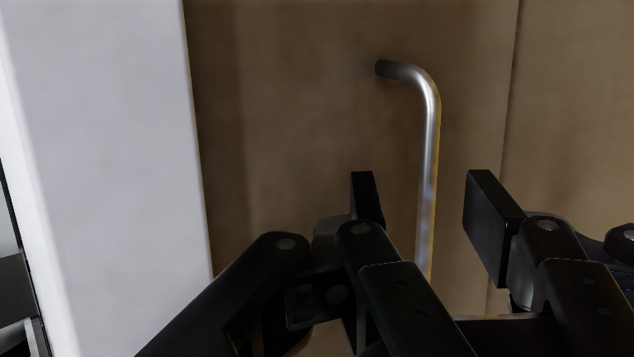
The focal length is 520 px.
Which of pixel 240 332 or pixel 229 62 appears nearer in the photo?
pixel 240 332

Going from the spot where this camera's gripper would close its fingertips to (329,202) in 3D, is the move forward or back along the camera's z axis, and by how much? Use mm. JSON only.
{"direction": "forward", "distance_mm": 23}

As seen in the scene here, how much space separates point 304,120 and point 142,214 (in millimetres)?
72

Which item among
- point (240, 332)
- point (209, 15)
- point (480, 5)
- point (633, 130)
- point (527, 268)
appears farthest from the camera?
point (633, 130)

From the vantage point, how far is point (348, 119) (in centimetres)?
18.8

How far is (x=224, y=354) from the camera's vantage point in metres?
0.086

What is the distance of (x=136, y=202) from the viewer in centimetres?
12.2

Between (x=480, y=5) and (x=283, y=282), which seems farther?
(x=480, y=5)

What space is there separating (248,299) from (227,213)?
74mm

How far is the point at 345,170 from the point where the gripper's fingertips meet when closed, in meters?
0.033

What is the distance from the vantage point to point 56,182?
0.363 ft

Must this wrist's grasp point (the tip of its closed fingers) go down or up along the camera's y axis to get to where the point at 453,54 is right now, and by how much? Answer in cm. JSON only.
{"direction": "up", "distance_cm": 5.7}

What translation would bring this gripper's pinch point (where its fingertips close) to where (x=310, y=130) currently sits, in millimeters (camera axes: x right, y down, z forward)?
(-35, -23, 8)

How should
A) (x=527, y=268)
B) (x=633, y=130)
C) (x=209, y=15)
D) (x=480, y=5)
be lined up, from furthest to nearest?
(x=633, y=130) > (x=480, y=5) > (x=209, y=15) > (x=527, y=268)

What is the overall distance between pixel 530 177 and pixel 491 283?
0.061 meters

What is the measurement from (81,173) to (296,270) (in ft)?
0.170

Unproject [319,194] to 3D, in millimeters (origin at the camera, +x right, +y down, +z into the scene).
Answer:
(1, 6, 191)

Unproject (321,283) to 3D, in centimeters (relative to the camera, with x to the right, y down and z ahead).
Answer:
(0.1, 2.4, 12.0)

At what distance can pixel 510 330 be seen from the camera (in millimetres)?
95

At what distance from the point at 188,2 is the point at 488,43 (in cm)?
13.2

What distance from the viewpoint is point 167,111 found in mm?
120

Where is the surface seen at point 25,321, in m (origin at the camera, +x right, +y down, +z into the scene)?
(-0.288, 0.140, 0.508)

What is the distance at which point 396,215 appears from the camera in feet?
0.714

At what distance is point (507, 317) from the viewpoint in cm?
9.9

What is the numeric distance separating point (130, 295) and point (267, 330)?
0.115ft

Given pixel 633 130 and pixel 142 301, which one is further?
pixel 633 130

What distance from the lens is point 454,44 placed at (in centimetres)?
20.7
